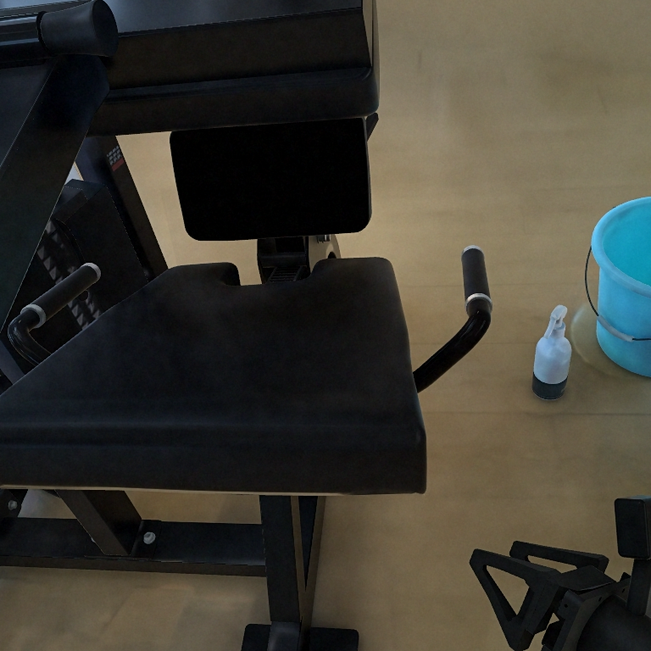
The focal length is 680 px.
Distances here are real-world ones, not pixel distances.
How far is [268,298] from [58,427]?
0.333 metres

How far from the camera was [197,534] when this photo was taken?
1.253 meters

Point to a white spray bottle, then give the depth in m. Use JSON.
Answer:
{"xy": [548, 386], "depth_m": 1.406}

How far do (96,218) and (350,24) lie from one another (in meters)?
1.100

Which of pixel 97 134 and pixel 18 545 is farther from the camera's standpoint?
pixel 18 545

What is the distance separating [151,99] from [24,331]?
524 millimetres

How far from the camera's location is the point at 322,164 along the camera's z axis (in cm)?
103.1

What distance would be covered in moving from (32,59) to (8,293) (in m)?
0.151

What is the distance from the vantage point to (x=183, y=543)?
4.080 ft

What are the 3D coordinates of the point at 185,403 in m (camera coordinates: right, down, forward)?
(-0.143, 0.079, 0.691)

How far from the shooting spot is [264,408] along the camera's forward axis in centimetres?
67.2

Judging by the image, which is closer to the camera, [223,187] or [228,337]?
[228,337]

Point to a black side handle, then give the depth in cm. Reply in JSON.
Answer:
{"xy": [476, 296], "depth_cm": 82.6}

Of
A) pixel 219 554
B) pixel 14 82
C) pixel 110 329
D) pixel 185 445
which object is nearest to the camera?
pixel 14 82

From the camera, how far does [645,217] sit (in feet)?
4.763

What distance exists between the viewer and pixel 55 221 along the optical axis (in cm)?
130.4

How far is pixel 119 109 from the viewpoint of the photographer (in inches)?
19.25

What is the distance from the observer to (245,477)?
667 mm

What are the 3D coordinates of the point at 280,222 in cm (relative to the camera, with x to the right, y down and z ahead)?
(-7.1, -16.3, 107.7)
